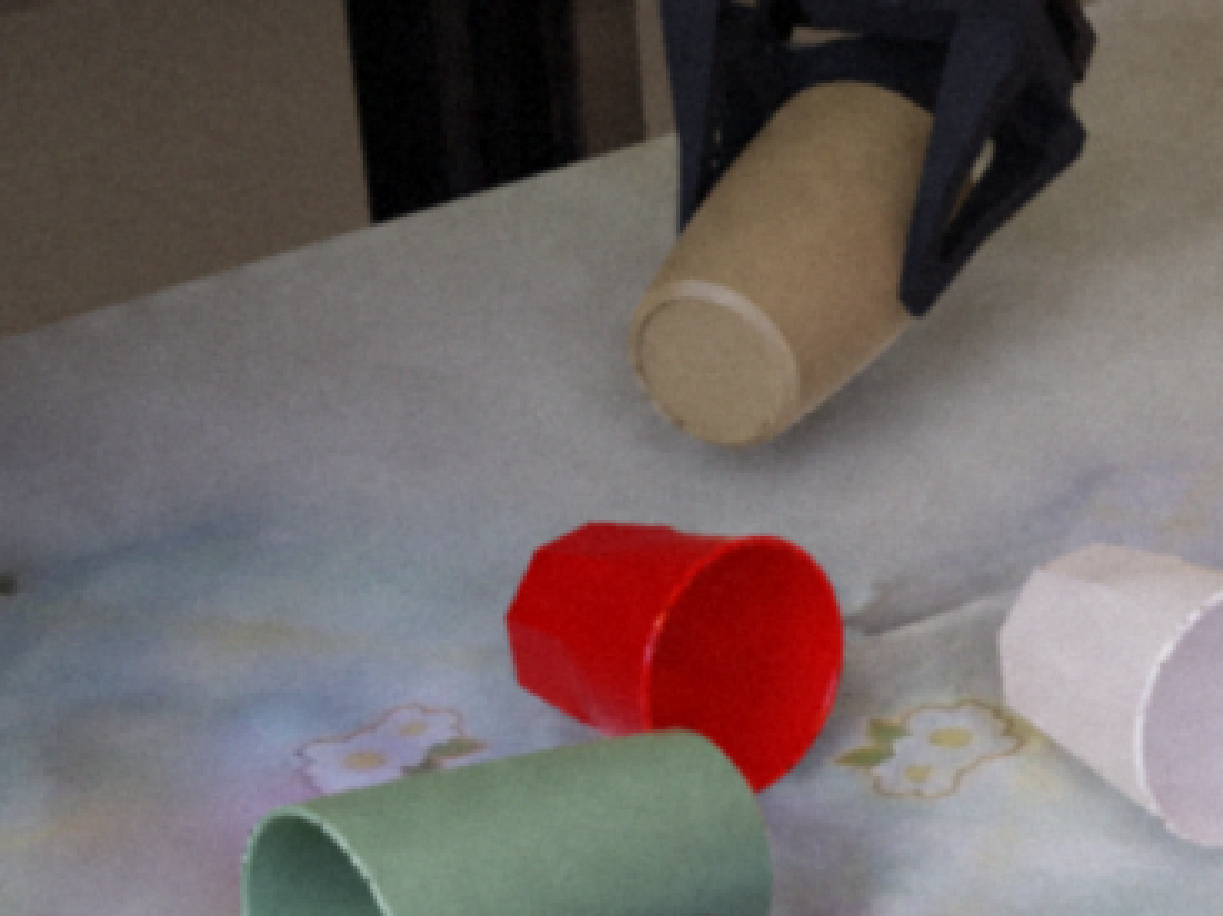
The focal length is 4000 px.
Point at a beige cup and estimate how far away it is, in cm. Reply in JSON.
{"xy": [731, 291], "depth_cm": 106.8}
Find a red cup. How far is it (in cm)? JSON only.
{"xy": [581, 624], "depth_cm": 96.6}
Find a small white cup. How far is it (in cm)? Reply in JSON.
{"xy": [1161, 704], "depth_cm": 98.3}
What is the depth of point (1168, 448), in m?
1.11
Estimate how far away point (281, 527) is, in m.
1.11
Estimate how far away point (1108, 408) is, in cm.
113.3
